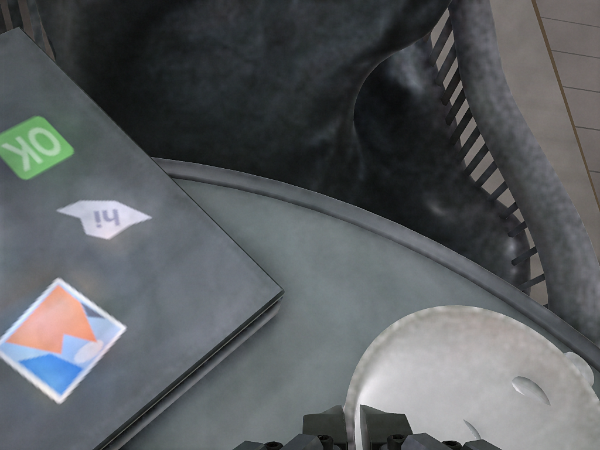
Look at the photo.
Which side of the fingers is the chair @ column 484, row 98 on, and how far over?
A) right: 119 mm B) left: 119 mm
A) right: 119 mm
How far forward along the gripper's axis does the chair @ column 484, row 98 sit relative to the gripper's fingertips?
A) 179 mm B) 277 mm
B) 277 mm
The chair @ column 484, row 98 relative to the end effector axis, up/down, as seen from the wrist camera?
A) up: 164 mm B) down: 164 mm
A) up: 164 mm
